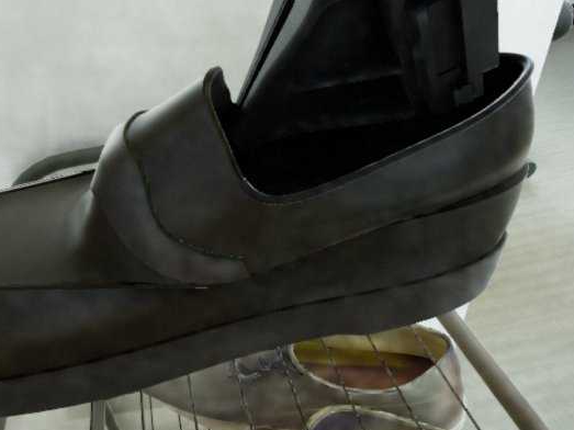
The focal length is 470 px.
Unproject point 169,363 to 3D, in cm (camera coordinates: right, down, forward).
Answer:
(-4.5, 5.7, 17.7)

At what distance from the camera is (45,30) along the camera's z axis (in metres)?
0.291

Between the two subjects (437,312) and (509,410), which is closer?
(437,312)

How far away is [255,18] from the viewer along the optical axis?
1.078 feet

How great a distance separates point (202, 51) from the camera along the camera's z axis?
1.084 ft

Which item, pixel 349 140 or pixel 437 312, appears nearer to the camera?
pixel 437 312

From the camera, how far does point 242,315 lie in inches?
7.08

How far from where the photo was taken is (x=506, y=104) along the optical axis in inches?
7.08

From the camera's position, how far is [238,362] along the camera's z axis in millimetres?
397

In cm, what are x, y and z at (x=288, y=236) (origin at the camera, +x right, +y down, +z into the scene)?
(0.0, 0.7, 16.1)

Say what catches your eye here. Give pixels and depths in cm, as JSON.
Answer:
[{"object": "shoe rack", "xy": [481, 362], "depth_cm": 27.7}]

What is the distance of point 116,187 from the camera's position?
0.144m

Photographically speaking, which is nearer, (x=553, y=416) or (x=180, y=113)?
(x=180, y=113)

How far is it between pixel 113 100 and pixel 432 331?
0.322 meters

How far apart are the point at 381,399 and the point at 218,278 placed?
280mm

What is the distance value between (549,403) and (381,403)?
58.8 cm

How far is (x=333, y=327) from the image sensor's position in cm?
19.8

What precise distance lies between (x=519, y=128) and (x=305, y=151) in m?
0.093
